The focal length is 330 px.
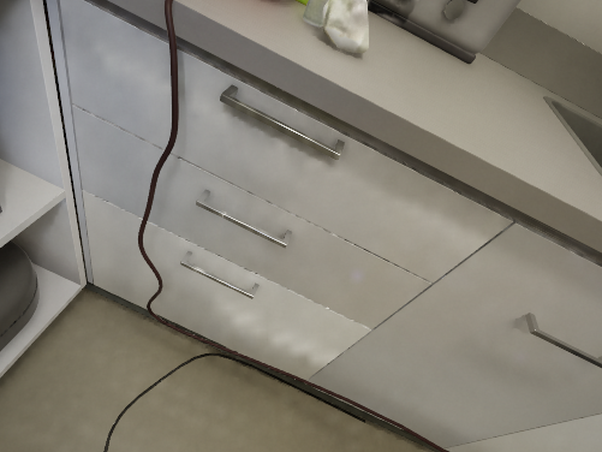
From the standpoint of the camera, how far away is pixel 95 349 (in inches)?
35.52

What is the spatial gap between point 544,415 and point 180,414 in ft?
2.889

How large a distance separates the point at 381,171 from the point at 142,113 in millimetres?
363

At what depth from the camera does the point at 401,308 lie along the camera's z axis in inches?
24.91

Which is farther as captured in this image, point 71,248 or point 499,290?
point 71,248

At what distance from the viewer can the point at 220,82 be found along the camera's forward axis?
0.429 metres

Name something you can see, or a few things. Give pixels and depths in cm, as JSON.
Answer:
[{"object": "small bottle", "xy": [311, 11], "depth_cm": 46.6}, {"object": "drawer", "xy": [353, 189], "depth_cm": 48.6}, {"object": "crumpled paper", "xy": [347, 13], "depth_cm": 42.0}, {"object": "toaster", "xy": [437, 5], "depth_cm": 65.4}]

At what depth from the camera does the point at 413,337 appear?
26.76 inches

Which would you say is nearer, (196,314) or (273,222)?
(273,222)

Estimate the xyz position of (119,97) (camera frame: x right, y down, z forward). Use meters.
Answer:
(-0.271, -0.190, 0.481)

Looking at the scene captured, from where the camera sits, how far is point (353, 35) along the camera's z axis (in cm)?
43.2

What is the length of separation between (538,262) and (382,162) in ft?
0.892

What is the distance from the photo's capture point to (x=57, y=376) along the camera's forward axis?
0.827 metres

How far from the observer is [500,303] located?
561 mm

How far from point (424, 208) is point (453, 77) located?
0.275m

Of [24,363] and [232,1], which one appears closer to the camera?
[232,1]

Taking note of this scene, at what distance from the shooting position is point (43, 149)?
21.98 inches

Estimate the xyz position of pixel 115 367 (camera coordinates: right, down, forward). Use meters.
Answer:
(-0.521, 0.397, 0.895)
